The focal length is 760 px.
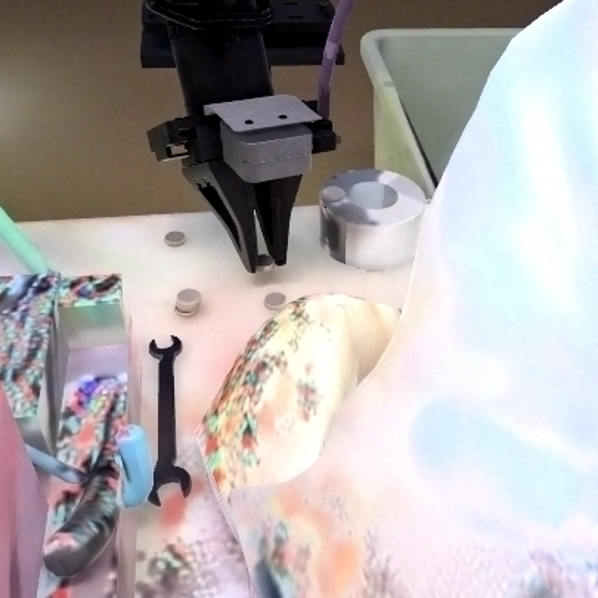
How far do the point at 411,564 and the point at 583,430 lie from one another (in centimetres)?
8.1

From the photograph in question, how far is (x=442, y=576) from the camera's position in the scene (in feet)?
0.86

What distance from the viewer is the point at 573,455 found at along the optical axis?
254 mm

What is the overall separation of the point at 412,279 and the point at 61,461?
7.33 inches

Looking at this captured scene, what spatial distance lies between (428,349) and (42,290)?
205 millimetres

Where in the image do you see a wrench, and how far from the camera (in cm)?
[164,470], 41.0 cm

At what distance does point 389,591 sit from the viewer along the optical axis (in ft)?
0.90

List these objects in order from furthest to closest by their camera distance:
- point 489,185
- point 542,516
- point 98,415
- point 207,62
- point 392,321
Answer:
point 207,62
point 392,321
point 98,415
point 489,185
point 542,516

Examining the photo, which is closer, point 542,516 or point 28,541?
point 542,516

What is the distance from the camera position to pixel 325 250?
0.57m

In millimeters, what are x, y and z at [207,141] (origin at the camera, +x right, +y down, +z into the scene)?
(-53, -94, 466)

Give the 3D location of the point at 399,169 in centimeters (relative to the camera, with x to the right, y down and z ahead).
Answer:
(18.1, -23.1, 135.1)

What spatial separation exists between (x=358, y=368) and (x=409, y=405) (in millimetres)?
83

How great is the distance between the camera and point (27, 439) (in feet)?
1.15

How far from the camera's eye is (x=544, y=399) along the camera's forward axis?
0.910 feet

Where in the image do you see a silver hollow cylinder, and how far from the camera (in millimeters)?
(384, 213), 539 millimeters

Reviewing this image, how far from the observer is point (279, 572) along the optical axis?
0.32 meters

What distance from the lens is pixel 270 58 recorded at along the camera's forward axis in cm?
81.8

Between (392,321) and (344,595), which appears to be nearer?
(344,595)
